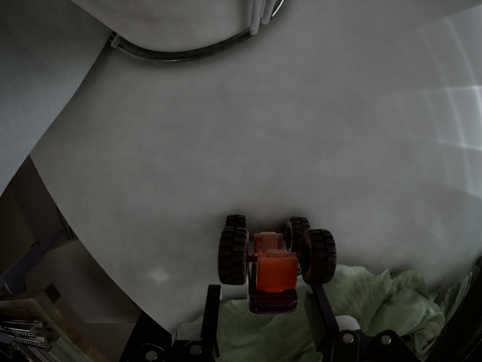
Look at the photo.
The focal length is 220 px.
To grab the surface at (x=436, y=121), do I steer left or right? -> right
Shift the hand to face the surface at (x=215, y=149): how much over and up or down? In inches, please. A rough figure will do. -> left: 1, up: 3
Along the approach direction, how far is the surface at (x=215, y=149) past the fingertips? In inches, please. A rough figure will do. Number only. -> 2
